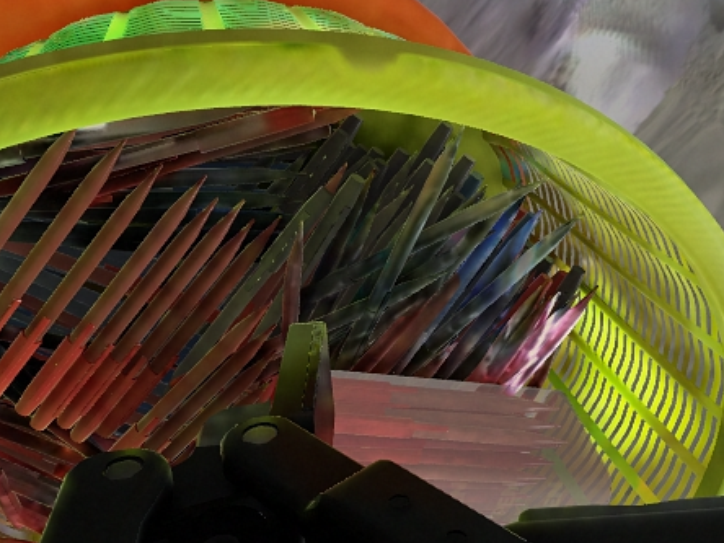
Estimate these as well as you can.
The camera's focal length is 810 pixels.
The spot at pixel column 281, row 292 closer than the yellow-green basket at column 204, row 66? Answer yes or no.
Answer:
No.
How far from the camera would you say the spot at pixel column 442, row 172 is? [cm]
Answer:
The spot at pixel column 442, row 172 sits about 31.8cm away.
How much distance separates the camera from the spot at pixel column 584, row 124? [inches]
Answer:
I'd estimate 8.6in.
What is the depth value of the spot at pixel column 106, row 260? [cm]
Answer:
Close to 38.9cm.
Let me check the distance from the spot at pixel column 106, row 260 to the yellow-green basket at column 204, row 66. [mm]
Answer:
That's roughly 223mm.
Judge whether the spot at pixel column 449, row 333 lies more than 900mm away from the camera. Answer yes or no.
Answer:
No.
